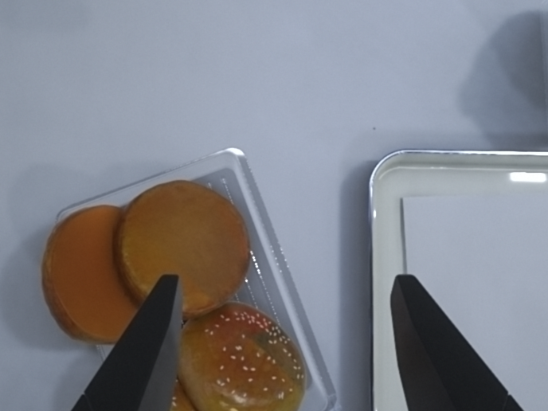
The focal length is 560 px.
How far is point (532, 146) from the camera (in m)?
0.44
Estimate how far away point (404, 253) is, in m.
0.43
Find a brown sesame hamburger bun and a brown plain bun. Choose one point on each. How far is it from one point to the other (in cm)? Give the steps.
Brown sesame hamburger bun: pixel (266, 381), depth ≈ 35.2 cm
Brown plain bun: pixel (166, 229), depth ≈ 38.5 cm
Offset across the image ≈ 11.5 cm
Depth offset = 38.5 - 35.2 = 3.3 cm
Distance = sqrt(offset across the image^2 + depth offset^2) = sqrt(11.5^2 + 3.3^2) = 12.0 cm
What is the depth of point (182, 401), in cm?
34.4
